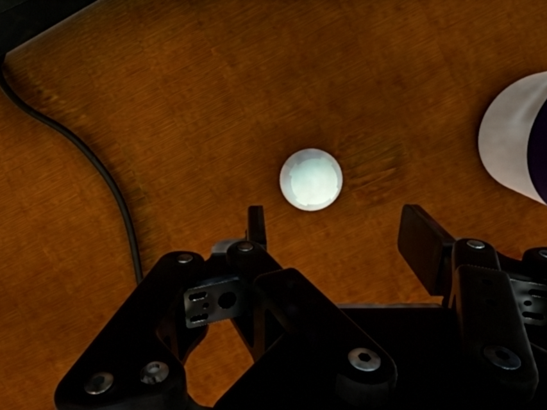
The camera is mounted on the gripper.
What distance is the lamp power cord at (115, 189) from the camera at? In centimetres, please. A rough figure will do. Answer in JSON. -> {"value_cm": 25}
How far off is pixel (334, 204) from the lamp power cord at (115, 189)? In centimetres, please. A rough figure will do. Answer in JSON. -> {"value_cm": 14}
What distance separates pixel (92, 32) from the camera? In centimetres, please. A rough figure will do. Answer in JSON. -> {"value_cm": 27}
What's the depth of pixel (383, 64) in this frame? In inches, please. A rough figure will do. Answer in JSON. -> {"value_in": 10}
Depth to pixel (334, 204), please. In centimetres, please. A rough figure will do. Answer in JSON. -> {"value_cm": 26}
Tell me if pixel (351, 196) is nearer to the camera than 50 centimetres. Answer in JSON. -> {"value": true}
